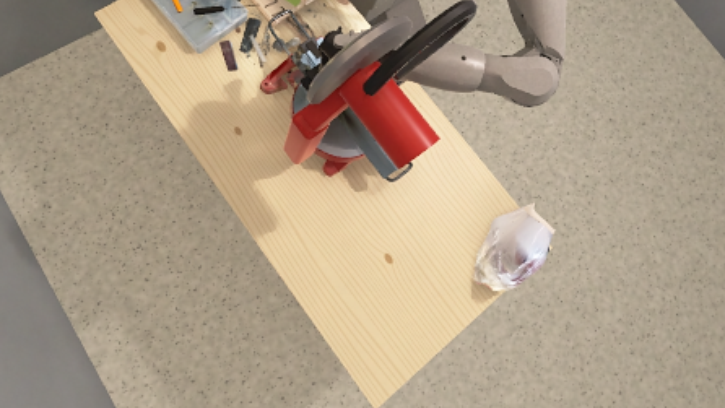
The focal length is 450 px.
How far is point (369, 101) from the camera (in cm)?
88.1
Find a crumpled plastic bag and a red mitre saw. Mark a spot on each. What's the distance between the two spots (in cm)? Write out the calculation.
Crumpled plastic bag: pixel (499, 267), depth ≈ 122.1 cm
Red mitre saw: pixel (377, 108), depth ≈ 87.6 cm
Gap across the image ≈ 55.9 cm
Depth gap = 122.1 - 87.6 = 34.5 cm
Total distance = √(gap across the image² + depth gap²) = √(55.9² + 34.5²) = 65.7 cm
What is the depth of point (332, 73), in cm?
85.4
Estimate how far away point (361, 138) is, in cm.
126.4
